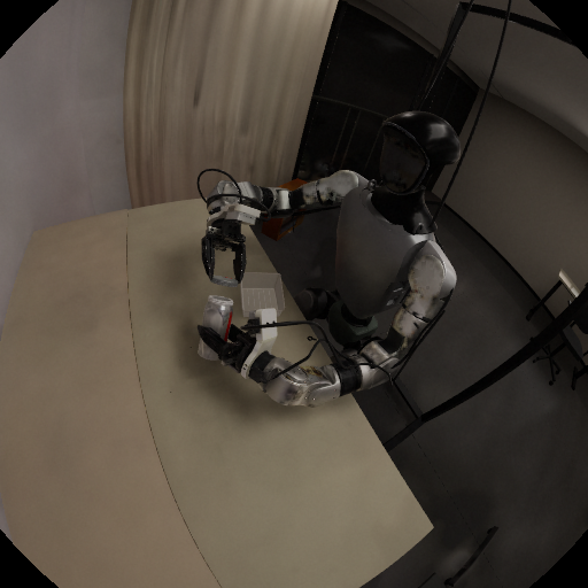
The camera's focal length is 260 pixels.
Which is nearer to the camera, would you say: the point at (x=35, y=245) or the point at (x=372, y=531)?
=> The point at (x=372, y=531)
Tell me how far it is between the point at (x=441, y=471) and the jar near (x=214, y=316). A rough figure will do.
=> 154 cm
what depth is the jar near (x=214, y=316) at
A rough figure will do.
=> 42 cm
How far is the point at (x=441, y=471) from me, looking through this camera? A rough figure will do.
=> 108 cm
Measured from the camera, is the point at (x=355, y=539) farther than the point at (x=123, y=242)? Write 1 for yes and 0 for no.
=> 0
How far is the point at (x=372, y=531) located from the point at (x=35, y=245)? A rough figure will do.
=> 120 cm
how far away is the point at (x=231, y=38) from the camera in this shot
A rough figure will do.
=> 108 cm
